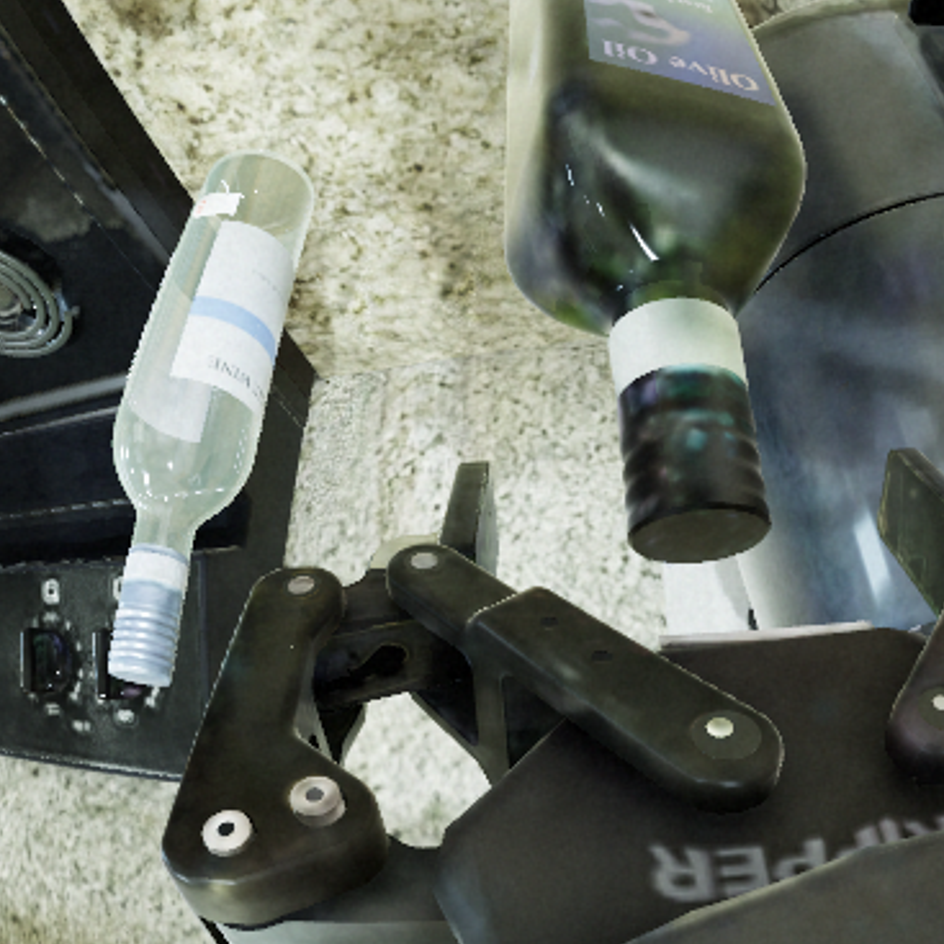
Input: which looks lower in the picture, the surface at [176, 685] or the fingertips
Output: The surface at [176, 685] is lower in the picture.
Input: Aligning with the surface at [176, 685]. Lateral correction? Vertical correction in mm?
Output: Relative to where the gripper currently aims, the surface at [176, 685] lies 262 millimeters to the left and 226 millimeters down.
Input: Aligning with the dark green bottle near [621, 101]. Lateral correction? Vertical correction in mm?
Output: Relative to where the gripper currently aims, the dark green bottle near [621, 101] lies 14 millimeters to the left and 81 millimeters up.
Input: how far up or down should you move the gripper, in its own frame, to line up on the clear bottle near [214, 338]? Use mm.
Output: The gripper's vertical error to the clear bottle near [214, 338], expressed in its own frame, is 14 millimeters down.
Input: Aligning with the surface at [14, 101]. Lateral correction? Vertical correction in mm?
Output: Relative to where the gripper currently aims, the surface at [14, 101] lies 311 millimeters to the left and 120 millimeters up.
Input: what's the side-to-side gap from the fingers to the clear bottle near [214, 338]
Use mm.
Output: Laterally, the clear bottle near [214, 338] lies away from the gripper tips by 193 millimeters to the left.
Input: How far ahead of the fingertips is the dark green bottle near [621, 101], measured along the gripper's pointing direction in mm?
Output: In the gripper's forward direction, the gap from the tips to the dark green bottle near [621, 101] measures 36 millimeters.
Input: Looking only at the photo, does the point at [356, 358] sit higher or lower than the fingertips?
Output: The point at [356, 358] is higher in the photo.
